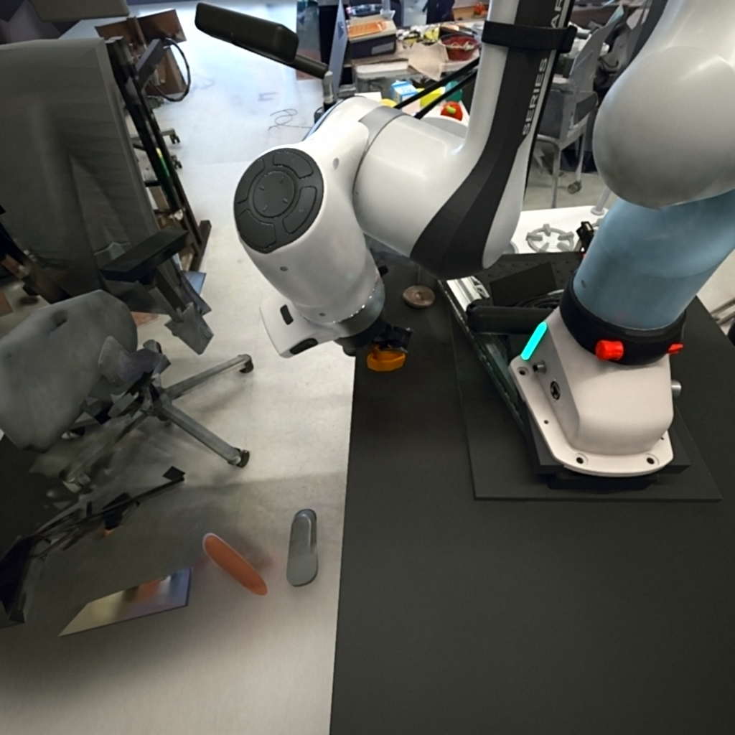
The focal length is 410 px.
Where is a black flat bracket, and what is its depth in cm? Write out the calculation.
Pixel: (502, 298)
Edges: (518, 272), (527, 298)
Size in the image = √((527 - 518)² + (298 - 272)²) = 28 px
Actual size ≈ 4.6 cm
Distance = focal length × actual size / size in the image = 410 × 4.6 / 28 = 67.4 cm
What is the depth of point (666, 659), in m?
0.429
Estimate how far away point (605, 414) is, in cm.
44.8
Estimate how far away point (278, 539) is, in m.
1.199
